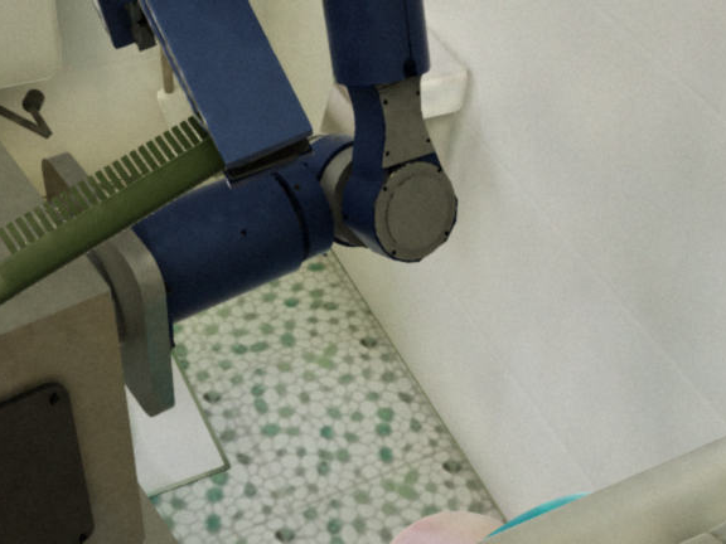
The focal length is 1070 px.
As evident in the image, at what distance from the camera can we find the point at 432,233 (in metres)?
0.748

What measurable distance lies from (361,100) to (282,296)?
4.348ft

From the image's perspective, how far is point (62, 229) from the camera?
11.65 inches

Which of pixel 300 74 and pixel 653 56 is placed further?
pixel 300 74

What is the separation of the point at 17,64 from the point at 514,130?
2.975 feet

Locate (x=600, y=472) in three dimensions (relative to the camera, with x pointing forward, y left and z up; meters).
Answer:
(1.394, -0.313, -0.265)

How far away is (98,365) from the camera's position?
62.7 cm

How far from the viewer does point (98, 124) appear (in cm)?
211.3

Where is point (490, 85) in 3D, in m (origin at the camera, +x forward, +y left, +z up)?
(1.392, -0.168, 0.245)

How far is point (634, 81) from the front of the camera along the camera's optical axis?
3.668 feet

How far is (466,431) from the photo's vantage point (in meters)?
1.754

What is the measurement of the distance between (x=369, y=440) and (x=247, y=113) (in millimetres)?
1533

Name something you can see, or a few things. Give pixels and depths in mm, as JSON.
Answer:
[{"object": "green tail comb", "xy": [56, 244], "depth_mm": 294}]

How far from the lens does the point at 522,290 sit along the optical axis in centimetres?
145.8

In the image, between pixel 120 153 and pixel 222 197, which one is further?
pixel 120 153

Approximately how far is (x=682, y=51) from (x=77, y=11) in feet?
4.066

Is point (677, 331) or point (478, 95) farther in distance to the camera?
point (478, 95)

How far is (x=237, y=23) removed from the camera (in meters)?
0.312
